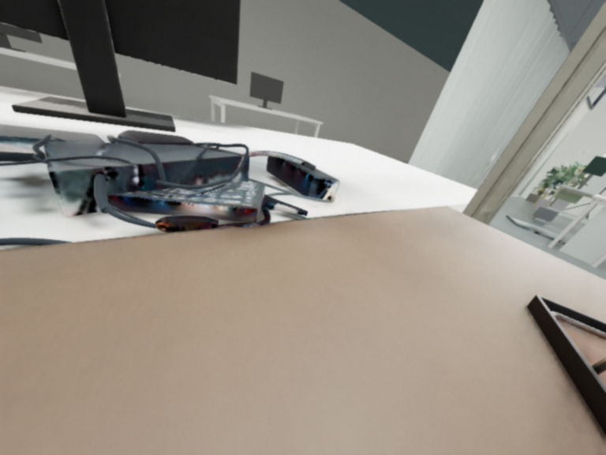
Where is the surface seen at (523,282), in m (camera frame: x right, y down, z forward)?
(0.230, 0.057, 0.213)

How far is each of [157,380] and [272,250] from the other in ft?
0.335

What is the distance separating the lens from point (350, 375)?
0.099m

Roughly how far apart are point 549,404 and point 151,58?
2.349 feet

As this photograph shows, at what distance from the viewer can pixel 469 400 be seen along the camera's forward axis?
0.101 m

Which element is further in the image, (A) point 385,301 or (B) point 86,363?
(A) point 385,301

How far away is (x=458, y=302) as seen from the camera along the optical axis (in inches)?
6.40

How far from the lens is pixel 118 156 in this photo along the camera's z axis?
0.193m

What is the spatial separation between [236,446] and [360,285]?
0.371ft

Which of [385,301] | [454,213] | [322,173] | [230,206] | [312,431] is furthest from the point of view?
[454,213]

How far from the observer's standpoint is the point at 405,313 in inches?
5.55

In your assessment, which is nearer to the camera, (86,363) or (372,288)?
(86,363)

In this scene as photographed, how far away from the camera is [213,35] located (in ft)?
1.506

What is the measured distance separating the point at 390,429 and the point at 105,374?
4.63 inches

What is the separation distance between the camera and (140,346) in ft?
0.300

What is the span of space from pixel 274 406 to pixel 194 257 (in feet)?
0.336

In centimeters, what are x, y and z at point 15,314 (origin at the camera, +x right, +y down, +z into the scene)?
(-12.9, 3.9, 9.1)

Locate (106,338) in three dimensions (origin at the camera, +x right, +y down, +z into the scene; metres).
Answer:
(-0.088, 0.050, 0.091)

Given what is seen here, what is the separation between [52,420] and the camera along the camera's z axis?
68 millimetres

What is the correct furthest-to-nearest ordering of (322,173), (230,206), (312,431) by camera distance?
(322,173) → (230,206) → (312,431)

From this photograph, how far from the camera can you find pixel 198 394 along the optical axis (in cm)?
8.1

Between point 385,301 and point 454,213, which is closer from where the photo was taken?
point 385,301

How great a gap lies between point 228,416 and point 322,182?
9.91 inches
